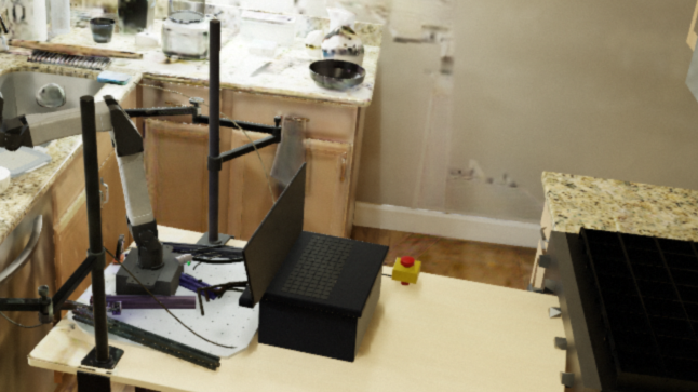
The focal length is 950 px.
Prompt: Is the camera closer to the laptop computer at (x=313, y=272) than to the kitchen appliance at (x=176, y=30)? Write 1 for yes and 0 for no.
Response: 1

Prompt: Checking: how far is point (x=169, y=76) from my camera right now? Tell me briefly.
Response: Somewhere near 12.0 feet.

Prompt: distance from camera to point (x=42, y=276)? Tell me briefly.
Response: 9.5 feet.

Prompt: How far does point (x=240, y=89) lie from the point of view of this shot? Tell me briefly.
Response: 11.9 feet from the camera.

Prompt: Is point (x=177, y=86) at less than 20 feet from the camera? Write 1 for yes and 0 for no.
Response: 1

